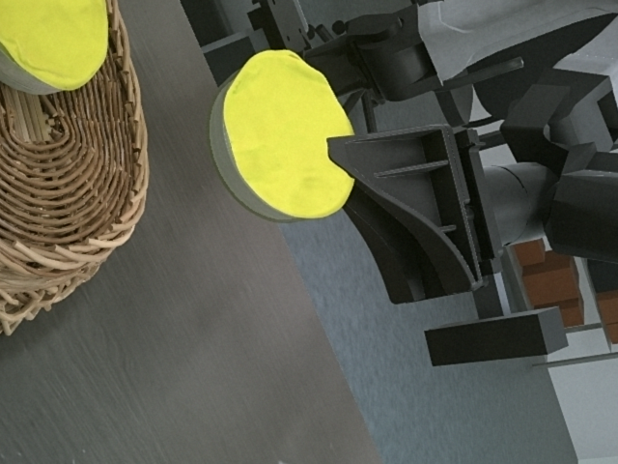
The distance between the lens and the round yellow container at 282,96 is 40.4 cm.
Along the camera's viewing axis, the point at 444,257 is 44.3 cm out.
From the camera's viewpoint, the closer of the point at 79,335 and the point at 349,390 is the point at 79,335.
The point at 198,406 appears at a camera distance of 54.9 cm.
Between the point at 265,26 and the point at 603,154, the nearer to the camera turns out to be the point at 603,154.
